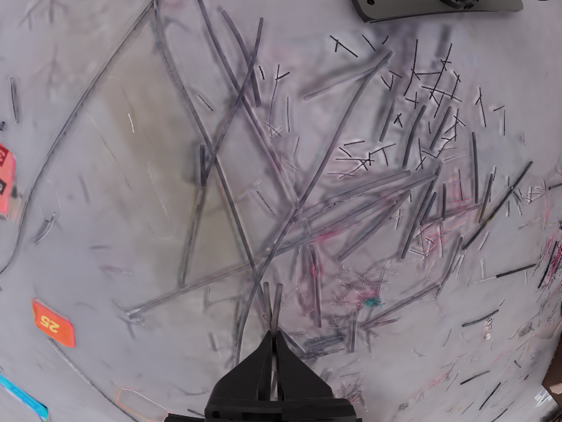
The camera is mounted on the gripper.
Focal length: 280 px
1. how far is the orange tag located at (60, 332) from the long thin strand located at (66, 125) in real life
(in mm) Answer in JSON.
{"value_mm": 242}
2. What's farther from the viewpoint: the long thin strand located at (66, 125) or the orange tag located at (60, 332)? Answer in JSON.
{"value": "orange tag"}
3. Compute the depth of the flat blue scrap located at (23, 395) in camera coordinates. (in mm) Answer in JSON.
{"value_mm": 290}
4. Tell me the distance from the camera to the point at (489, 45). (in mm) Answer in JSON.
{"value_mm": 182}
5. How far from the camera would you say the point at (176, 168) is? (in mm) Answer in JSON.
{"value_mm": 204}
